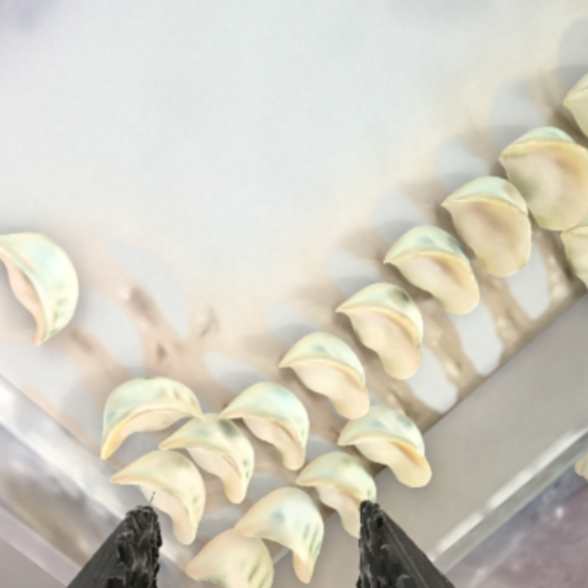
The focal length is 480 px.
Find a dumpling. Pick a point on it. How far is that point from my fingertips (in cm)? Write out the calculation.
Where the fingertips would meet: at (257, 526), depth ~ 10.1 cm
Dumpling: at (28, 266), depth ~ 19.5 cm
Forward = object depth - fingertip depth = 19.5 - 10.1 = 9.4 cm
Right of the fingertips ~ -9.1 cm
Down from the fingertips ~ -6.0 cm
Straight-line distance = sqrt(forward**2 + right**2 + down**2) = sqrt(9.4**2 + (-9.1)**2 + (-6.0)**2) = 14.4 cm
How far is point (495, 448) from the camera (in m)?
0.242
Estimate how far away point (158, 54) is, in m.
0.210
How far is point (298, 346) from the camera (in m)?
0.230
